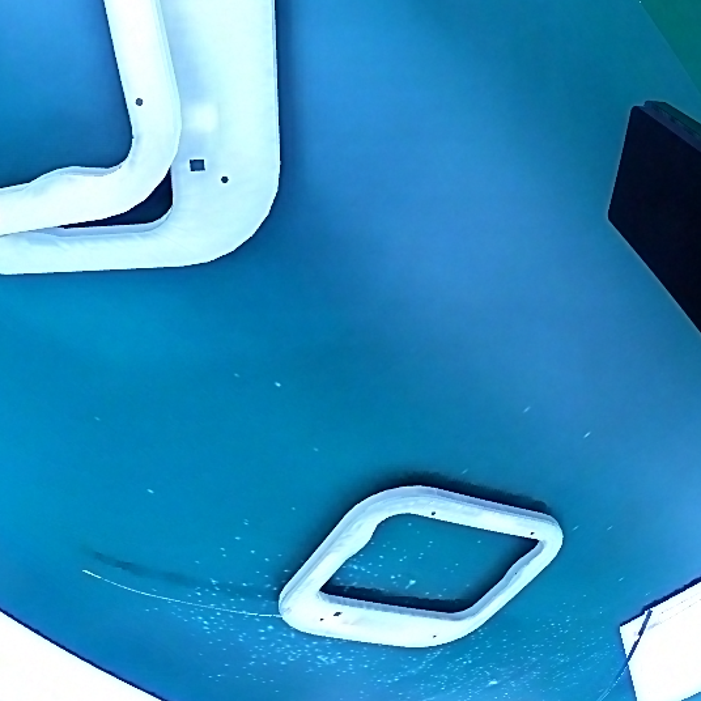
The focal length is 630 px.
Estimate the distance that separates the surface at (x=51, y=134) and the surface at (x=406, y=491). 14.7 cm
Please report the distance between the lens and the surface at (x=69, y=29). 11.5 cm
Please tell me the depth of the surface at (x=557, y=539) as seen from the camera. 22.7 cm
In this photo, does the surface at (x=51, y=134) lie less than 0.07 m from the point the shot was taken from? no
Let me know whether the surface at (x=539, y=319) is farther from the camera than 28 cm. no
